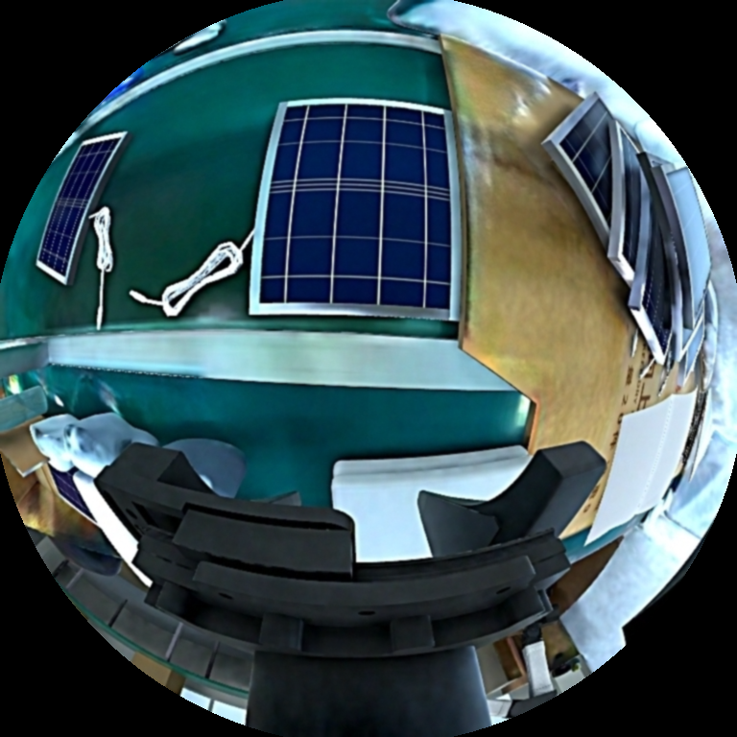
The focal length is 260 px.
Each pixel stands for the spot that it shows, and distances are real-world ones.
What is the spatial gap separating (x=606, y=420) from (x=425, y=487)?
9.99 inches

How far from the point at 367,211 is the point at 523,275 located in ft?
0.46

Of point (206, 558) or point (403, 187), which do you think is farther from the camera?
point (403, 187)

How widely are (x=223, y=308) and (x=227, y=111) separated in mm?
232

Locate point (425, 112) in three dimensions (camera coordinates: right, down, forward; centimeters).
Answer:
(5.4, -24.3, 15.8)

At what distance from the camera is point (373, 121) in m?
0.16

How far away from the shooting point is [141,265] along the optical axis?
182 mm

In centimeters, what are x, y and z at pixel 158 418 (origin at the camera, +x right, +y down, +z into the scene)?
(-21.4, 5.1, 20.2)

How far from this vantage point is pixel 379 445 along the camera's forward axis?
0.714ft

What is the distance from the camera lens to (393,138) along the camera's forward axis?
0.541 ft

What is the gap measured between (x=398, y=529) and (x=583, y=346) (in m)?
0.25

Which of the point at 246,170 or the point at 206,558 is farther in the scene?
the point at 246,170

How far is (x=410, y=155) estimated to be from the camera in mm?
169

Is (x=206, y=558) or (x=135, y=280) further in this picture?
(x=135, y=280)

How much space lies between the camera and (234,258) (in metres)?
0.18

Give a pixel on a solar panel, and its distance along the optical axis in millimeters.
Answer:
(369, 169), 171 millimeters

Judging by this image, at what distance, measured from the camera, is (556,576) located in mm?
27

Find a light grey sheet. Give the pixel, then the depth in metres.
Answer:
(634, 471), 0.241 metres

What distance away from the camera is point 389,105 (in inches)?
6.08
